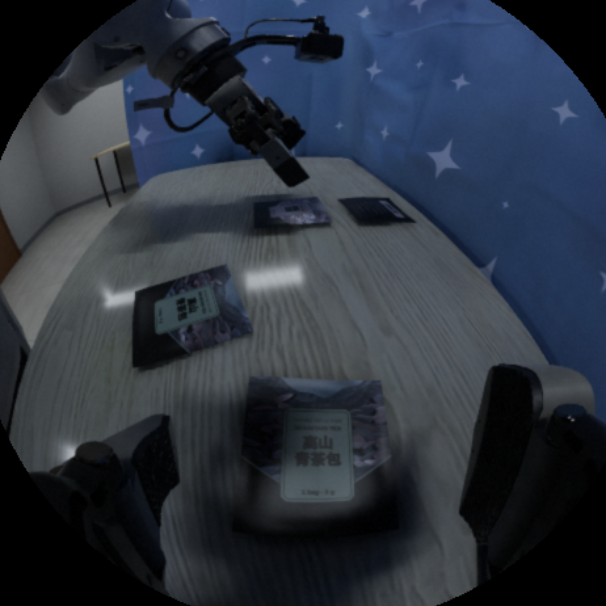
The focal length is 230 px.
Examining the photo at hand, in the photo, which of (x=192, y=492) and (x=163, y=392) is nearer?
(x=192, y=492)

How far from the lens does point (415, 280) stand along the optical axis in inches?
7.83

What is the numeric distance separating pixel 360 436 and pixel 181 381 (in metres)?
0.111

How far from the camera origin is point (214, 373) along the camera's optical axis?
0.135 meters

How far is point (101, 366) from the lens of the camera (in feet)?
0.415

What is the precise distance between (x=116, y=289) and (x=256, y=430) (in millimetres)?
192

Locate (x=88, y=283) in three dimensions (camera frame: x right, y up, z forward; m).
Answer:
(-0.240, 0.017, 0.183)

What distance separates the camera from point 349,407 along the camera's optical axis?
0.119 m

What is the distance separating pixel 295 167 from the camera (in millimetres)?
182

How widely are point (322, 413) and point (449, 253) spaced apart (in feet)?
0.760

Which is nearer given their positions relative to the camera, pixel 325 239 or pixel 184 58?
pixel 184 58

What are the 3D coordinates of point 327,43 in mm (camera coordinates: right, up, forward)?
(17, 224, 111)

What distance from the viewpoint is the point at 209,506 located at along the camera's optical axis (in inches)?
3.19

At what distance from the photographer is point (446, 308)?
17.5 cm

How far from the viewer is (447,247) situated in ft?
0.798

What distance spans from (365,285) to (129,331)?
0.655ft

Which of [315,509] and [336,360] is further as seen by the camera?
[336,360]
